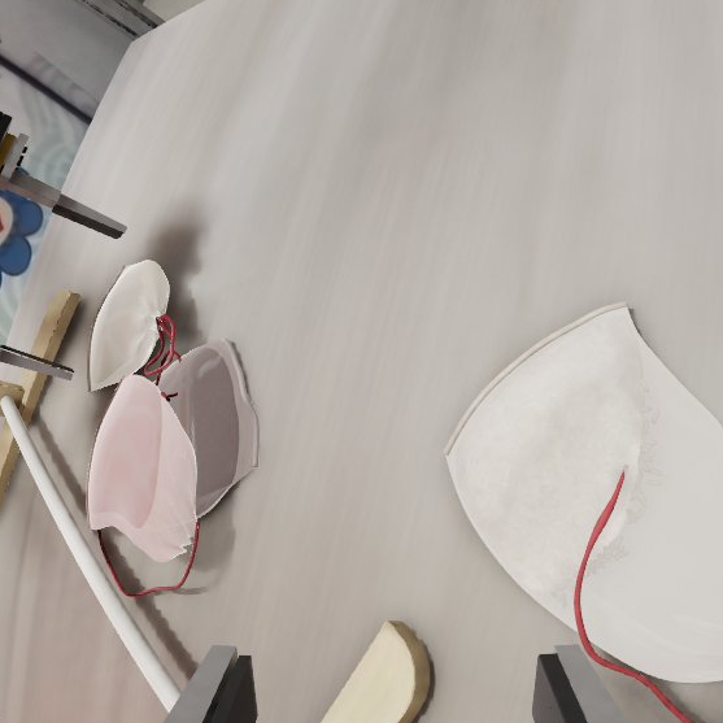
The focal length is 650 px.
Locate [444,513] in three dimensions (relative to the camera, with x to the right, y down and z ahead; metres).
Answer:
(0.033, 0.061, 0.254)

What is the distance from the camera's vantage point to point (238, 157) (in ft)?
1.43

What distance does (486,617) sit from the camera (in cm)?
22.8

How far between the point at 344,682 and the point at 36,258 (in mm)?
561

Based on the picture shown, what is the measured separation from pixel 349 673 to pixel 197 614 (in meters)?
0.11

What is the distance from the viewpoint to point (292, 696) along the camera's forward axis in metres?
0.27

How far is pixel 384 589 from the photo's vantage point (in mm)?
259

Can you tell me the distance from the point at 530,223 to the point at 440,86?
4.58 inches

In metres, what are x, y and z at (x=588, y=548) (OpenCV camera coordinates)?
(0.075, 0.061, 0.199)

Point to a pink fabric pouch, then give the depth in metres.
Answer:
(133,456), 0.349 metres

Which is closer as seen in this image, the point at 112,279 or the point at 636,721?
the point at 636,721

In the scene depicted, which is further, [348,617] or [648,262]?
[348,617]

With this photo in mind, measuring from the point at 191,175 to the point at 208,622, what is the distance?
1.050ft

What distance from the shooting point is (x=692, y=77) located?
0.808 feet

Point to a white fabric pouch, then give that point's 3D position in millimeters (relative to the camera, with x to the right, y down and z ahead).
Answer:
(613,482), at (86, 40, 206)

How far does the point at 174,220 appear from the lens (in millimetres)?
459

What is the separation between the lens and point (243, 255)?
1.283ft

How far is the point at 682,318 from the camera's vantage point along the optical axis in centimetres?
22.0

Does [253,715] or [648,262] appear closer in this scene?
[253,715]
